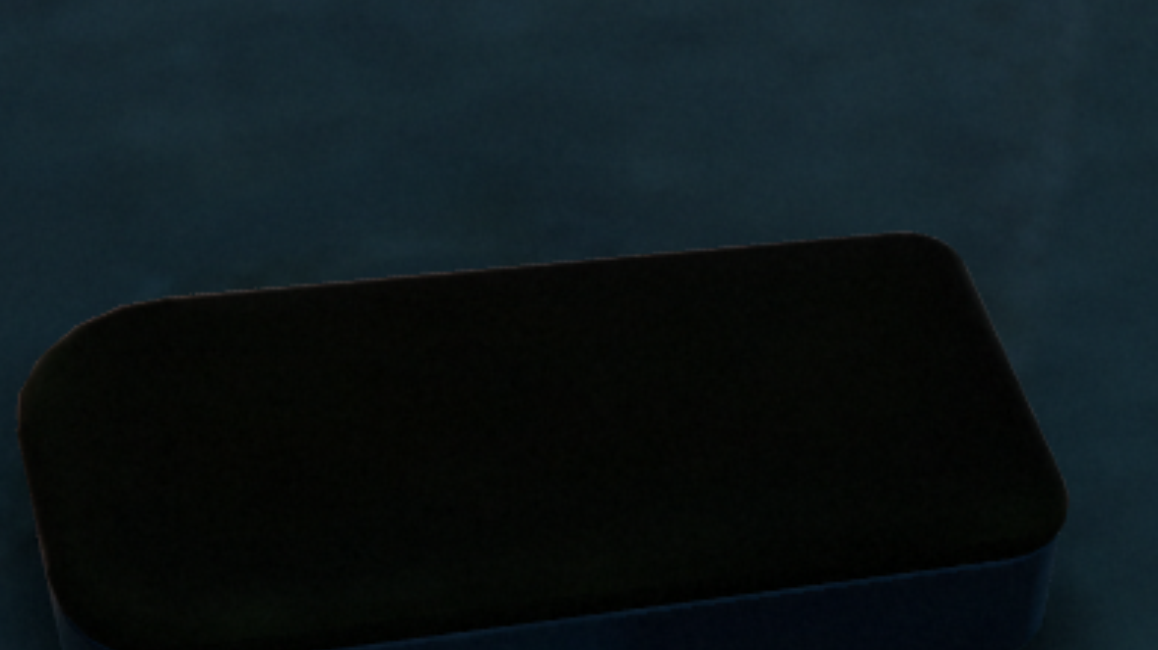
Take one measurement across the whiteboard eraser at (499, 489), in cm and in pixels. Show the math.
True size ≈ 11.5 cm
Edges: (42, 552), (1036, 416)
Size in the image = sqrt((1036 - 42)^2 + (552 - 416)^2) = 1003 px
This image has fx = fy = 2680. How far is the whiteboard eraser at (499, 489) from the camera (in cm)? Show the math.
Distance = focal length * true size / size in the image = 2680 * 11.5 / 1003 = 30.7 cm
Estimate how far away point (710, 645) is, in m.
0.301
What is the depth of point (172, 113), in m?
0.401
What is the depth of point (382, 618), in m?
0.292
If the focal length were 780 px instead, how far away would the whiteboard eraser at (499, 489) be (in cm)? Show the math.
Distance = focal length * true size / size in the image = 780 * 11.5 / 1003 = 8.9 cm
